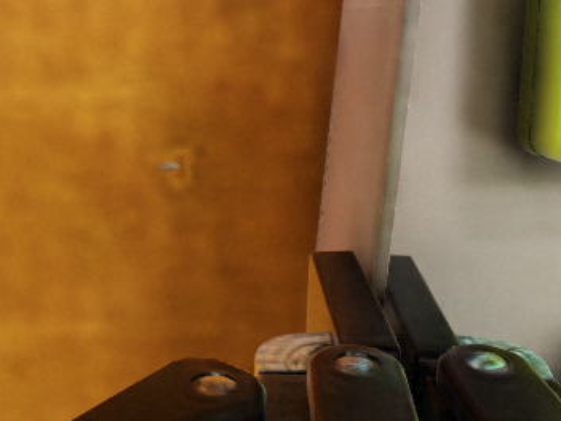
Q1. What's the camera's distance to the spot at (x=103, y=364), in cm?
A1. The depth is 20.7 cm.

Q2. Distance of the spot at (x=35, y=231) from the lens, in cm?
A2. Somewhere near 20.0 cm.

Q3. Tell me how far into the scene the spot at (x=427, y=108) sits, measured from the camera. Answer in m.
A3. Close to 0.198 m.

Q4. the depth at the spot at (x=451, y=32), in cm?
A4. About 19.6 cm.

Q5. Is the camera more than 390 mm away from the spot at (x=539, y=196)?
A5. No.

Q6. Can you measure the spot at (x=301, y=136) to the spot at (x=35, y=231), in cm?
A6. ~5.8 cm

